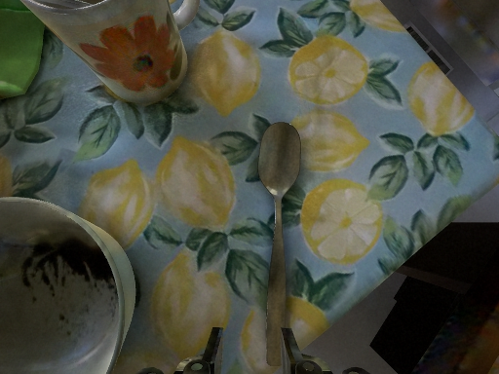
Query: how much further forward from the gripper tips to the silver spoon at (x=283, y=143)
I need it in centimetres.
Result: 4.3
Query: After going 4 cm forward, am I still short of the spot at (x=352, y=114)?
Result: yes
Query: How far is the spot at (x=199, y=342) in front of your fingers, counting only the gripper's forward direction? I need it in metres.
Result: 0.048
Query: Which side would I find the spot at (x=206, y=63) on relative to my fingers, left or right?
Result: left
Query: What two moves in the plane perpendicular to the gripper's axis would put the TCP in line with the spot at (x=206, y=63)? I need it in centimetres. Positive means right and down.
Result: (-4.5, -23.1)
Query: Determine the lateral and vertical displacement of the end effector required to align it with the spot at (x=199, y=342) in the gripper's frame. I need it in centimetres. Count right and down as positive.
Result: (-4.4, 2.5)
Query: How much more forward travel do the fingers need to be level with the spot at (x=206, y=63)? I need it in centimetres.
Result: 5.5
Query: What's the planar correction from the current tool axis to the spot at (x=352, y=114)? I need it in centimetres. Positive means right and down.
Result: (9.9, -18.0)
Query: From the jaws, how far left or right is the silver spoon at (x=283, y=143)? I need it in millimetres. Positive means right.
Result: 28
